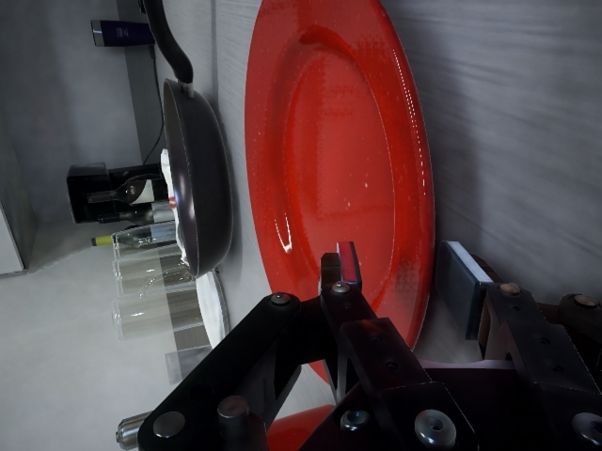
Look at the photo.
Question: Along the viewing direction, how far away is the wine bottle at <151, 191>?
Answer: about 1246 mm

Question: How far is the dark blue flask at <113, 37> from where the picture was taken?
Answer: about 1251 mm

Question: How far does the black frying pan at <200, 172> lie from the point of view of this shot?
Answer: about 502 mm

Question: Please tell me the depth of pixel <59, 429> as seen from the camera.
Answer: about 834 mm

Question: From the camera, how far is pixel <520, 443>?
Answer: about 74 mm

Question: How far away from the viewer does pixel <99, 174> sit?
Answer: about 1302 mm

Question: Measure how much further back pixel <99, 305> is relative to pixel <53, 400>.
Answer: about 269 mm

Question: In this photo, does pixel <267, 309> lie less than 70 mm from the point the shot was taken from?
Answer: nope

